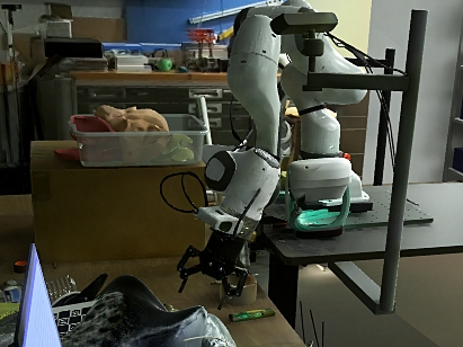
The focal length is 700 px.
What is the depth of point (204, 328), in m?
1.346
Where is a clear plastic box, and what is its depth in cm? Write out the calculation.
Position in the image: (130, 148)
Opposite edges: (76, 141), (203, 138)
Span in the image = sqrt((203 - 76)**2 + (141 - 138)**2) = 127 px
Physical span ~ 32.6 cm
Depth = focal length * physical span / span in the image = 700 * 32.6 / 127 = 179.7 cm
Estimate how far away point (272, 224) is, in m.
1.884
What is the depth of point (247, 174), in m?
1.419
